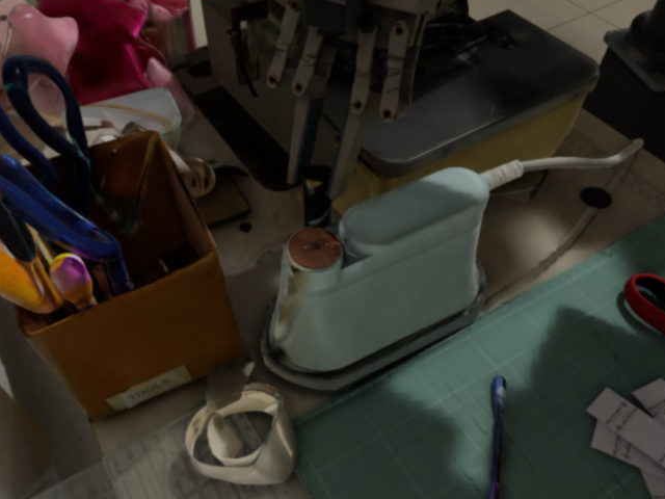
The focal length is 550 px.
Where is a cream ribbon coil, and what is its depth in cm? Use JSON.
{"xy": [267, 458], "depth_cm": 34.6}
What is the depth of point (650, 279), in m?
0.418
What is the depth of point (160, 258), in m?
0.384
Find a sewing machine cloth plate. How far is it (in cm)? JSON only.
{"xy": [449, 77], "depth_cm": 44.7}
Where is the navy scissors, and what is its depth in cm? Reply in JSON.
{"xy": [17, 79], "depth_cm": 31.1}
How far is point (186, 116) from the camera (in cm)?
57.7
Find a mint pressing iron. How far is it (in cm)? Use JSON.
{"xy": [349, 321], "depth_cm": 36.1}
